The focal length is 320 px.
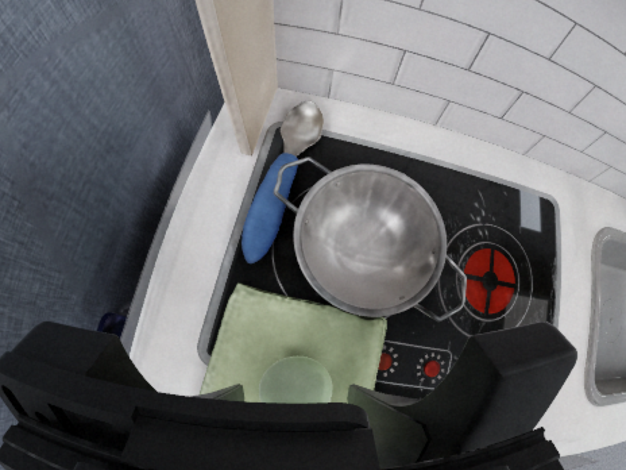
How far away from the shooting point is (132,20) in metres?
0.20

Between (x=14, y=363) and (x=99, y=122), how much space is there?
0.784 ft

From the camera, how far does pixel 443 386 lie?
0.187ft

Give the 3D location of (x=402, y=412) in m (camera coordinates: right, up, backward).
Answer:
(0.025, -0.048, -0.077)

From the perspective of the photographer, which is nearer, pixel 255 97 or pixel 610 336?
pixel 255 97

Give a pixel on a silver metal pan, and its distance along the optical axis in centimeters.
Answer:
(401, 239), 22.5 centimeters

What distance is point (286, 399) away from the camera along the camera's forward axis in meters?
0.15

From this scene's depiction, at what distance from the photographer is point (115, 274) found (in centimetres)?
28.8

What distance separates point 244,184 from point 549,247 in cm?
26.6

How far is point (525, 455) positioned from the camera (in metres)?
0.03

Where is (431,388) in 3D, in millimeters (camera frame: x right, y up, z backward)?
(83, -108, -202)

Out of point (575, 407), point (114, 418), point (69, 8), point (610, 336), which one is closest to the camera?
point (114, 418)

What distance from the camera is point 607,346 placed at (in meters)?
0.28

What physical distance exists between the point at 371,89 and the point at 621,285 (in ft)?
1.39

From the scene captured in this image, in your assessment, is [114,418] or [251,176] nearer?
[114,418]

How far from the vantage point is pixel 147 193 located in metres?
0.32

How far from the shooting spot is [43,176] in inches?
6.45

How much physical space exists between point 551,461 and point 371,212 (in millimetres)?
206
